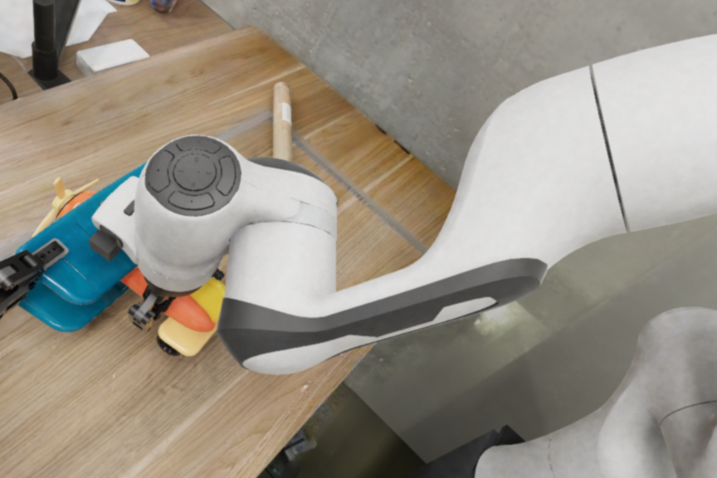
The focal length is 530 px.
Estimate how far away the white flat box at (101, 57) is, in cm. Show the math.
Physical size ≈ 13.7 cm
Edges: (77, 65), (140, 46)
Apparent size = √((140 − 77)² + (65 − 46)²) = 66 px
Depth = focal length × physical size / apparent size = 530 × 13.7 / 66 = 110.0 cm
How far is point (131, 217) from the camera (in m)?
0.519
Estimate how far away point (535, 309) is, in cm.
121.8
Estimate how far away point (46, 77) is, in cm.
102.9
